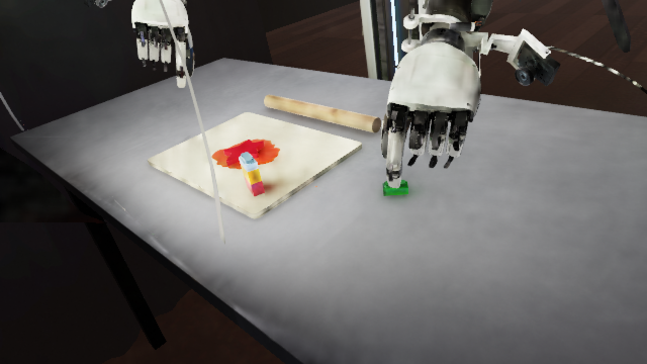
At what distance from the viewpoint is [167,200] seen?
62.0 centimetres

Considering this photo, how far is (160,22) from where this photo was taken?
72.9cm

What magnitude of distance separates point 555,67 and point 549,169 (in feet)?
0.51

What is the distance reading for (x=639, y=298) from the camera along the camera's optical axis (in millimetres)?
364

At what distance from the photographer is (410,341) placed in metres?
0.36

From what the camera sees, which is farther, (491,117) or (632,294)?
(491,117)

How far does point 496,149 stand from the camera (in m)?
0.61

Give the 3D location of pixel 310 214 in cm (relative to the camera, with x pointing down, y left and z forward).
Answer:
(4.1, 1.6, 53.9)

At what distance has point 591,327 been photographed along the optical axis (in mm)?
348

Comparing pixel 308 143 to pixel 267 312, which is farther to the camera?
pixel 308 143

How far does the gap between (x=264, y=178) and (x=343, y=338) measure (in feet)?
0.98

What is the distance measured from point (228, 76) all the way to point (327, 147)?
1.853 ft

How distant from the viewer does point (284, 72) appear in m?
1.08

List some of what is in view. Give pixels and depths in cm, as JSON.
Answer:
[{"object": "cream board", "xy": [289, 169], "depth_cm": 63.0}, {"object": "wooden rolling pin", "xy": [277, 103], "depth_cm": 84.3}, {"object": "red toy star", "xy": [253, 146], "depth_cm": 68.5}]

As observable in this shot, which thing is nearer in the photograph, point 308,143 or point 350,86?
point 308,143

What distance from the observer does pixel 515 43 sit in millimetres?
471

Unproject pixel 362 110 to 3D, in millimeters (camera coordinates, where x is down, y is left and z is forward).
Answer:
(-134, -73, 800)

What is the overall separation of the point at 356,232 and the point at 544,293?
0.658ft
